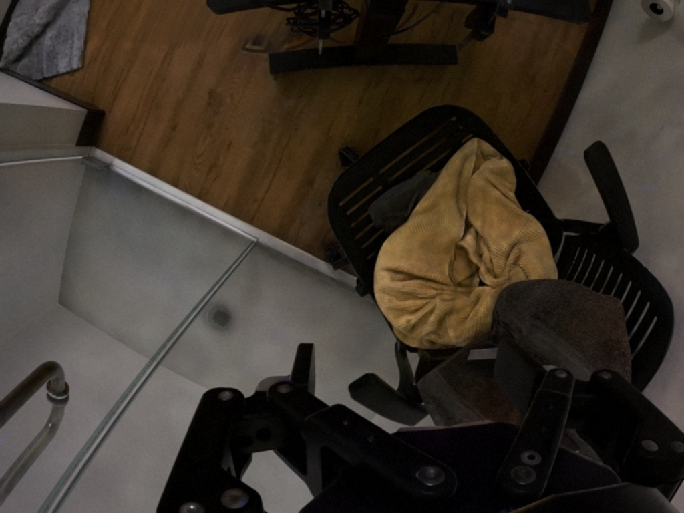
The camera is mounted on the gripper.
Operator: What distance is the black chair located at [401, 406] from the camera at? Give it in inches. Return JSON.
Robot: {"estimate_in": 21.1}
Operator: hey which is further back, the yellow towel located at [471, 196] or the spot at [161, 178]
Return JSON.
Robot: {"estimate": "spot at [161, 178]"}
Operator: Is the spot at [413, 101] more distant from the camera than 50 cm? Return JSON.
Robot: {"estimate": true}
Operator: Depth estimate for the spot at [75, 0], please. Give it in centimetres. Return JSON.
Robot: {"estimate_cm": 91.2}
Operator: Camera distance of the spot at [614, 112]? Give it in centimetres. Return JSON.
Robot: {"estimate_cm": 78.2}
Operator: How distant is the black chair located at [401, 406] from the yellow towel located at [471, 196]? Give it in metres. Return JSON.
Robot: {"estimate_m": 0.415}
